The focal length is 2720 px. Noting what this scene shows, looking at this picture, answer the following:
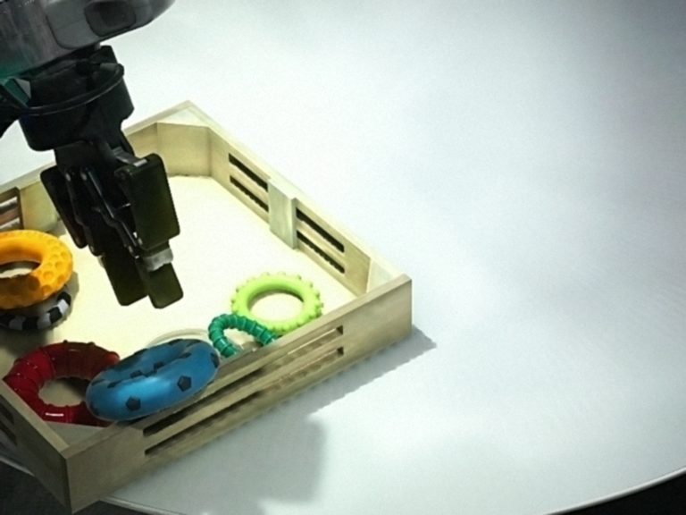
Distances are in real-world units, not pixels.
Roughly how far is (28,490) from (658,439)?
5.279 ft

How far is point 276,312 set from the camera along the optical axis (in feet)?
6.578

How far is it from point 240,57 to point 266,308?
32.4 centimetres

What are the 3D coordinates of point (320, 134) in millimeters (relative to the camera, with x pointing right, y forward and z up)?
(-18, 2177, 98)

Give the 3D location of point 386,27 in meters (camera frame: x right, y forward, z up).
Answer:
(0.037, 2.290, 0.194)

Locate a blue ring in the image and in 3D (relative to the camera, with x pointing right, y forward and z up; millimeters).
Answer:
(120, 400), at (-150, 1825, -96)

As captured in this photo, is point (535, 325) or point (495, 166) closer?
point (535, 325)

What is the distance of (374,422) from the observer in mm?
1919

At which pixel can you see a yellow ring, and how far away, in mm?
(34,286), 1990 mm

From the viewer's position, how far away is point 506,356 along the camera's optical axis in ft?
6.463

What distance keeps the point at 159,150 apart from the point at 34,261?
142 mm

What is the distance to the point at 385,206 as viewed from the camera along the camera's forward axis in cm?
210.5

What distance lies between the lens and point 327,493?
1.865 meters

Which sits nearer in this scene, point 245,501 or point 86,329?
point 245,501

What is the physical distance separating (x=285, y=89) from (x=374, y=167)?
12.7 cm

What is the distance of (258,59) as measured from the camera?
88.90 inches

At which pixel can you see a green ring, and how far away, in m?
(213, 329), 1.933 m

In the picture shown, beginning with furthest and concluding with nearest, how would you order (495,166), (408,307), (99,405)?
(495,166), (408,307), (99,405)

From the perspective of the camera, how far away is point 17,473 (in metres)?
3.403

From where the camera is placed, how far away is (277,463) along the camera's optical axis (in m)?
1.889
